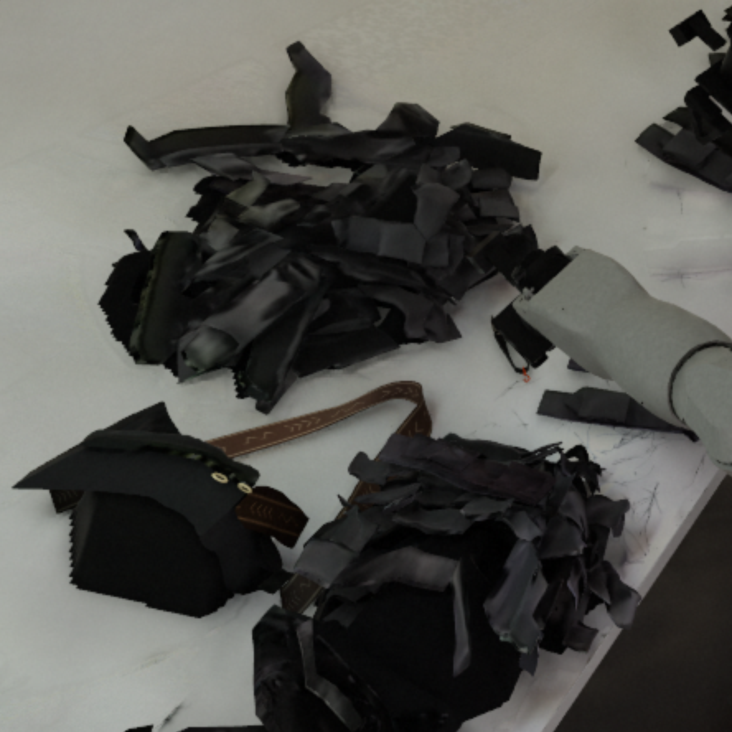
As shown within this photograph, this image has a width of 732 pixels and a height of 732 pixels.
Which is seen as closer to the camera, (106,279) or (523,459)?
(523,459)

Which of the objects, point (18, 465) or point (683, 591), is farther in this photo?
point (683, 591)

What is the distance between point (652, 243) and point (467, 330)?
0.27m

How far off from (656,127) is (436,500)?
82.3cm

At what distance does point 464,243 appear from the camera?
14.893 feet

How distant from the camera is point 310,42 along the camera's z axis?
495.3 centimetres

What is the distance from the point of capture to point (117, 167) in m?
4.79

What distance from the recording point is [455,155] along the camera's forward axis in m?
4.69

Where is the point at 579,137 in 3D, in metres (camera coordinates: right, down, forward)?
(0.267, -0.286, 4.776)

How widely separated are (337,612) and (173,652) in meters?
0.19

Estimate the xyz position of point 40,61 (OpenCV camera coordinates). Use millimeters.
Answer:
(-424, -397, 4959)

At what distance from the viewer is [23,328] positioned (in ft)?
15.01

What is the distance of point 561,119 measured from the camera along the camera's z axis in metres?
4.80

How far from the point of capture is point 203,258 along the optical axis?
4.60 meters

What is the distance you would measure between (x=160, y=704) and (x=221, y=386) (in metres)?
0.50

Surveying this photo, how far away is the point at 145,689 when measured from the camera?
413.2 cm

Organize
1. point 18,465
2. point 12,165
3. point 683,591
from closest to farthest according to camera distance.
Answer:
point 18,465
point 12,165
point 683,591
